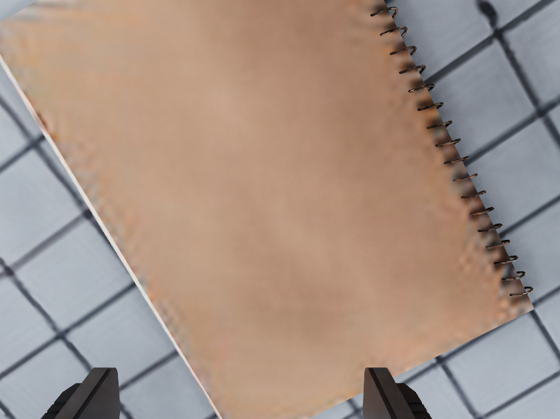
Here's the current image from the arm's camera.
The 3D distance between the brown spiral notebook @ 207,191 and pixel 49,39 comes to 87 mm.
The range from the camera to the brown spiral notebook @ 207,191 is 175 mm.
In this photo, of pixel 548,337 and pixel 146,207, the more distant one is pixel 548,337.
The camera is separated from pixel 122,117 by 169 mm.
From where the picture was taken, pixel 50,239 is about 188 mm away.
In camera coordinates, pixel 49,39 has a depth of 164 mm.
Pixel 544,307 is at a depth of 202 mm.
